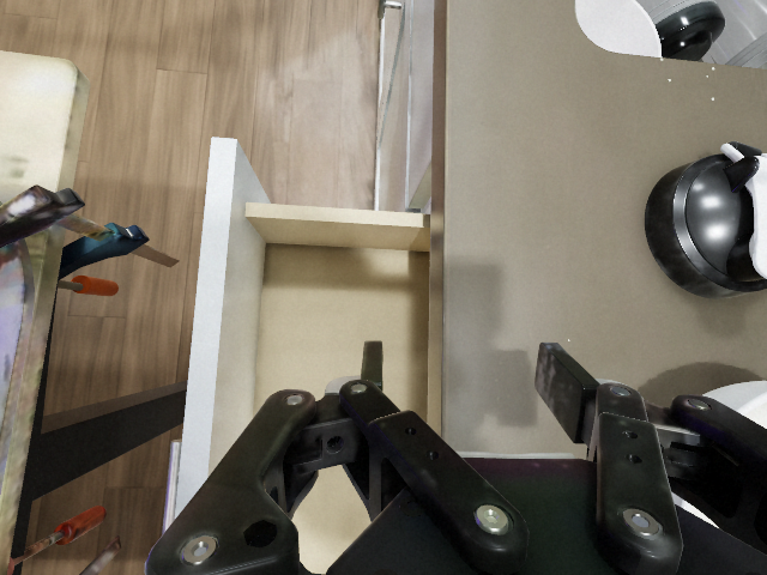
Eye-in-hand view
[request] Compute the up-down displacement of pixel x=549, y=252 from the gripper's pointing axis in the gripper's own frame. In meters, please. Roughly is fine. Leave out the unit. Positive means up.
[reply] 0.03
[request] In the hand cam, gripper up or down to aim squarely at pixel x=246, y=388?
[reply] down
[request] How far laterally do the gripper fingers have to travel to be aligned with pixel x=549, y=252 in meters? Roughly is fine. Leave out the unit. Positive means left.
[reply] -0.08
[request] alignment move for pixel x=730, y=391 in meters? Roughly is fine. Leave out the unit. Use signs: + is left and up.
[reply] [-0.15, -0.03]
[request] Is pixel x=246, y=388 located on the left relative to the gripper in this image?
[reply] Yes
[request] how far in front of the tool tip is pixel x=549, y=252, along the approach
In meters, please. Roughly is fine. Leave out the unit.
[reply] 0.10
